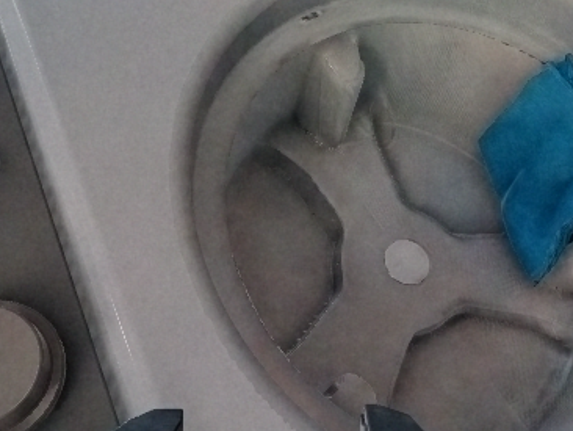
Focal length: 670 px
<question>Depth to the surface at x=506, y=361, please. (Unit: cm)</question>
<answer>38.5</answer>
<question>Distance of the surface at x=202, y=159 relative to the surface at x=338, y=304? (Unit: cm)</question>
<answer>12.3</answer>
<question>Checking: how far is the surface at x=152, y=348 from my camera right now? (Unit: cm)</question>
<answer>22.8</answer>
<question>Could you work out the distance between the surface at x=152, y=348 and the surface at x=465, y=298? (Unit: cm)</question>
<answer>21.4</answer>
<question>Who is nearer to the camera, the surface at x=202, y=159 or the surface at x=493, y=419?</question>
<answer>surface at x=202, y=159</answer>
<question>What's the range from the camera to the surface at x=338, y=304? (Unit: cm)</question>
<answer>36.7</answer>
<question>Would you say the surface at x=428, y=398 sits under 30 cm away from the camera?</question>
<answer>no</answer>
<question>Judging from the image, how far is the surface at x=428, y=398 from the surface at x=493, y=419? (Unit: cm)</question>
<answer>3.8</answer>
